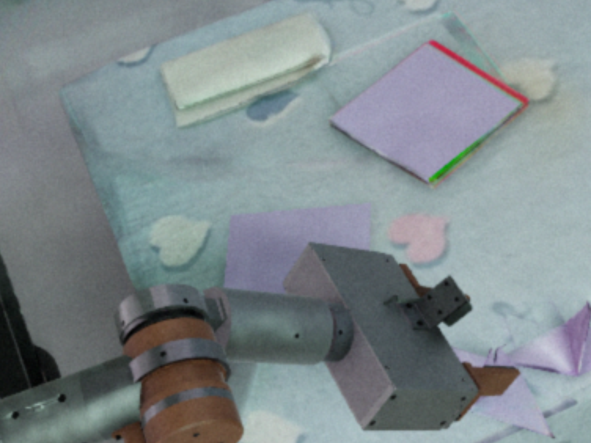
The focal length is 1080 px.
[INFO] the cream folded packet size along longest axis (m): 0.19
